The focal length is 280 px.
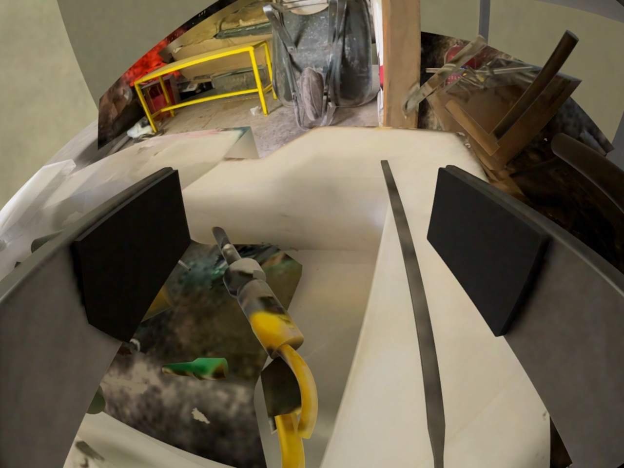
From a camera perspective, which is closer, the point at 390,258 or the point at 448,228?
the point at 448,228

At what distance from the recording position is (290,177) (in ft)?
0.753

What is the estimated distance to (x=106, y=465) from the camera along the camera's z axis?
0.084 meters

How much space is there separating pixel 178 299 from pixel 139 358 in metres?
0.069

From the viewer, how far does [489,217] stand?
0.059m

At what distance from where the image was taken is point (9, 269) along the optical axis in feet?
0.862

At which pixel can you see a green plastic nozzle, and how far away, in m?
(194, 369), 0.172 m

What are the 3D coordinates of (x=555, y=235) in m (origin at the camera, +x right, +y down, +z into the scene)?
(0.048, 0.000, 0.040)

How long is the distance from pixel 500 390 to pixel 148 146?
459 millimetres

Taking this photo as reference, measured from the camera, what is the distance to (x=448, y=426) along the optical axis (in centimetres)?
9.3

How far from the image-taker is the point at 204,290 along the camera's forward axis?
23.9 centimetres

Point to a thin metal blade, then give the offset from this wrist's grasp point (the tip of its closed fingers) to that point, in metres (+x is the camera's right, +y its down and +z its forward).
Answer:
(435, 426), offset (0.055, 0.095, 0.000)

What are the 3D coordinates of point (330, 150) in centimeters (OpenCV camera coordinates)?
(1.7, -7.9, 25.2)

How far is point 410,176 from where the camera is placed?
21.2 centimetres

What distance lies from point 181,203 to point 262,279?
0.468 ft

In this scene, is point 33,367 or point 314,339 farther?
point 314,339

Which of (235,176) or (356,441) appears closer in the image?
(356,441)

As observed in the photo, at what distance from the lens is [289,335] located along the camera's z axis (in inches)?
6.88

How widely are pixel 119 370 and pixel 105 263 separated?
0.224 meters
